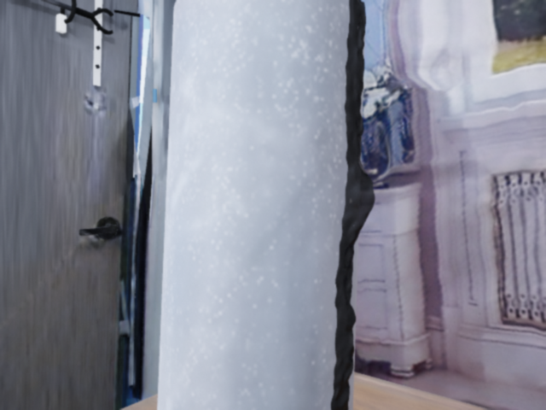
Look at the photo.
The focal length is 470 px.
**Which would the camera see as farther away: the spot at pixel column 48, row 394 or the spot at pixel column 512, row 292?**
Farther: the spot at pixel column 48, row 394

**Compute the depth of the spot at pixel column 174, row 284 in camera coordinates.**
The depth is 9.7 centimeters.

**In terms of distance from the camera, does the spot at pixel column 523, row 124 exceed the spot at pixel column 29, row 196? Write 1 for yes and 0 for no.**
0

